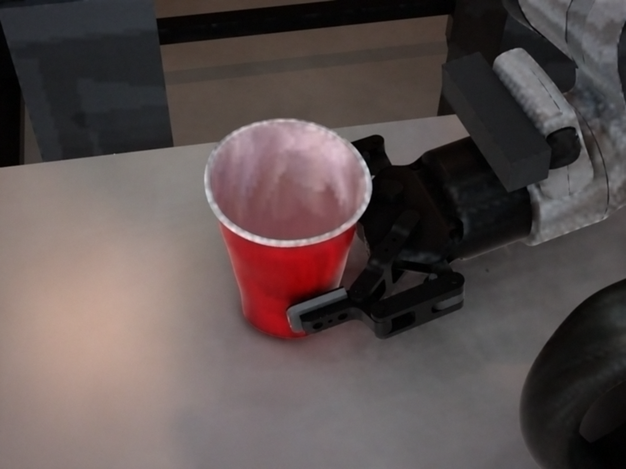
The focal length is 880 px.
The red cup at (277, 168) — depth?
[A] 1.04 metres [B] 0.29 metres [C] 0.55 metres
C
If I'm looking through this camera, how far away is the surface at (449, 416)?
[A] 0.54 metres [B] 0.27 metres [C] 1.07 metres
A
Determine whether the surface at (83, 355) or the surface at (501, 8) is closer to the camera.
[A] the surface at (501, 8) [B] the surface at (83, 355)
B
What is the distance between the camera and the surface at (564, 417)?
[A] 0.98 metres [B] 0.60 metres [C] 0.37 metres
C
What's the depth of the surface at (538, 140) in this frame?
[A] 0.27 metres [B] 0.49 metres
B
